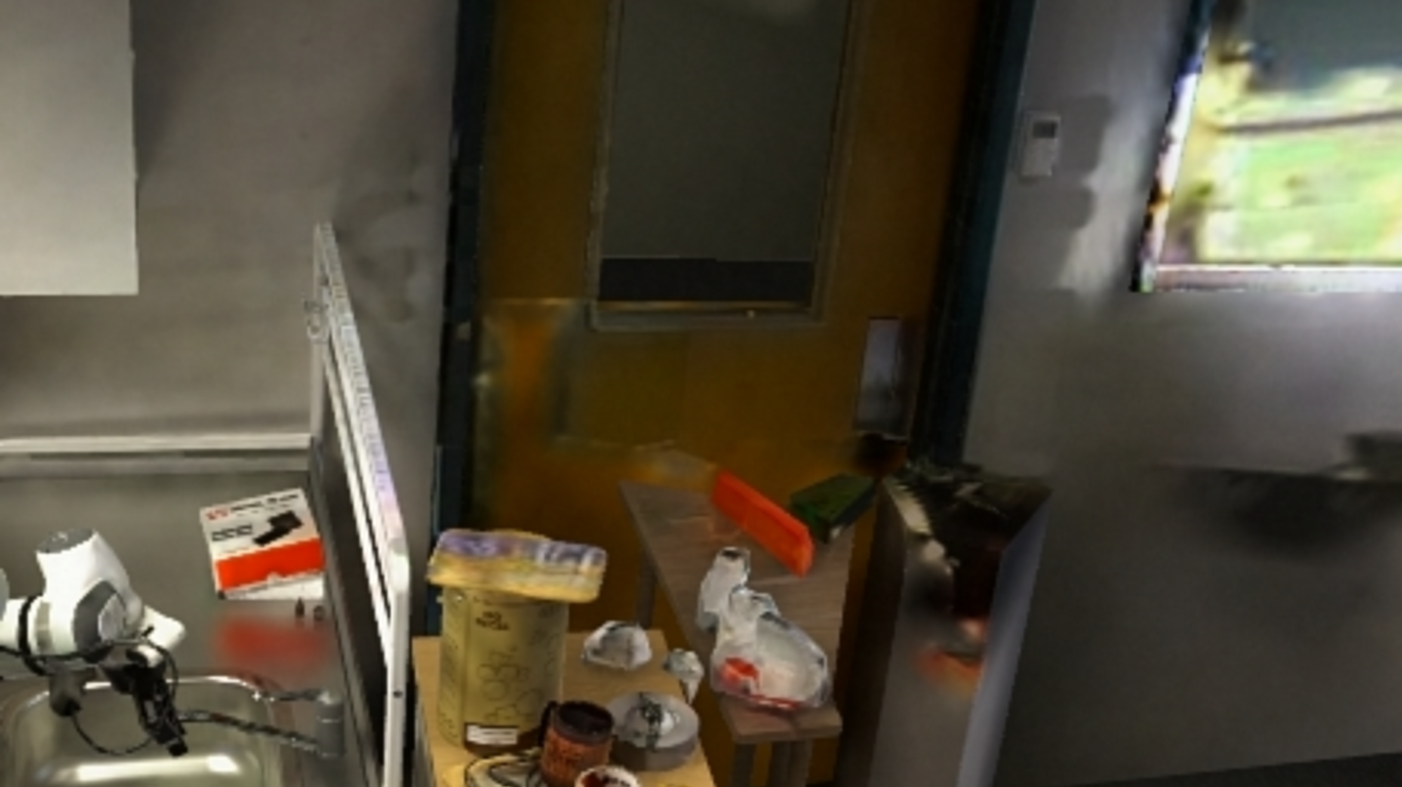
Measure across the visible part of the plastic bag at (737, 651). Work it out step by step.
Physical size ~ 14.6 cm
Edge pixels: (710, 672), (783, 618)
Size in pixels = sqrt((783 - 710)**2 + (672 - 618)**2) = 91 px
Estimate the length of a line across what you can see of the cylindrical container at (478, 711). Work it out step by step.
Physical size ~ 17.3 cm
Edge pixels: (440, 671), (562, 671)
Size in pixels = 562 - 440 = 122 px
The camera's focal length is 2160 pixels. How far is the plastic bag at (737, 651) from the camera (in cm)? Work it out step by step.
Distance = focal length * physical size / size in pixels = 2160 * 14.6 / 91 = 346.5 cm
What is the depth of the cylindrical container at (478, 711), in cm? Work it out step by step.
Distance = focal length * physical size / size in pixels = 2160 * 17.3 / 122 = 306.3 cm
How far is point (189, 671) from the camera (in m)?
3.215
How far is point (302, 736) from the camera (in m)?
3.065
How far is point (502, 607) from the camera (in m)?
3.027
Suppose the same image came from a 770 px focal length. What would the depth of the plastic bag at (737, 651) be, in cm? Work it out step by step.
Distance = focal length * physical size / size in pixels = 770 * 14.6 / 91 = 123.5 cm
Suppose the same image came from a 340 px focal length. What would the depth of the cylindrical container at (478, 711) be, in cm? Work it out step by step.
Distance = focal length * physical size / size in pixels = 340 * 17.3 / 122 = 48.2 cm
